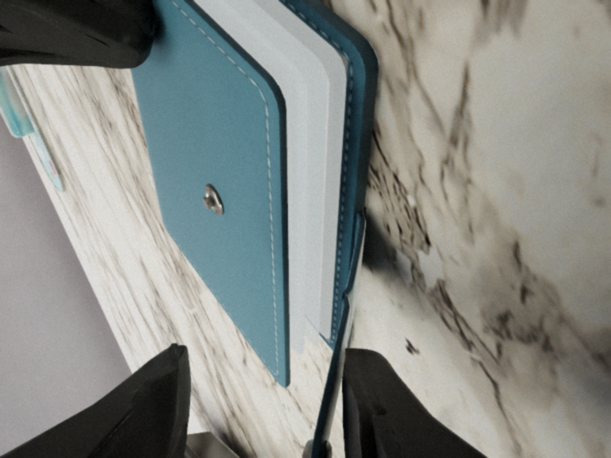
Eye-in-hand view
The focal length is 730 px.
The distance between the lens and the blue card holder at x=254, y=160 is 0.146 m.
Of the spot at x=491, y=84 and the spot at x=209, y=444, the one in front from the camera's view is the spot at x=491, y=84.
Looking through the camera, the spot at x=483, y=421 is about 0.161 m away.
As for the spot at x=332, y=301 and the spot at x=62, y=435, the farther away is the spot at x=332, y=301.
